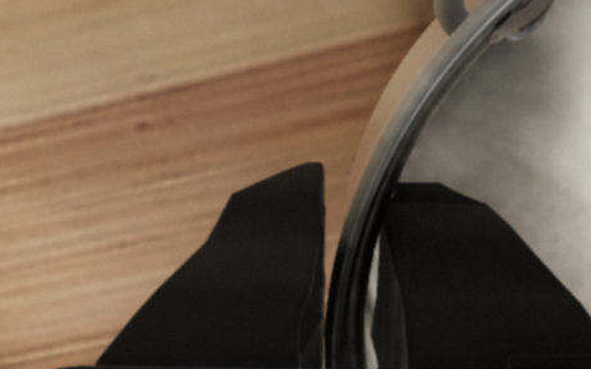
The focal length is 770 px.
Determine whether the surface at (x=389, y=222) is positioned at a distance of less than 0.1 m from the camera. Answer yes or no.

yes

Assess if the surface at (x=346, y=15) is at a larger distance from the camera than the surface at (x=407, y=185). Answer yes or no.

yes

Say the depth of the surface at (x=298, y=13). (in meters)

0.131

From where this photo was taken, how far away is the surface at (x=151, y=28) (meters)?

0.133

How far is the surface at (x=318, y=84) located from the surface at (x=389, y=222) (meters)?

0.061

Give me the range from the camera to the surface at (x=384, y=93). (in meters)

0.091

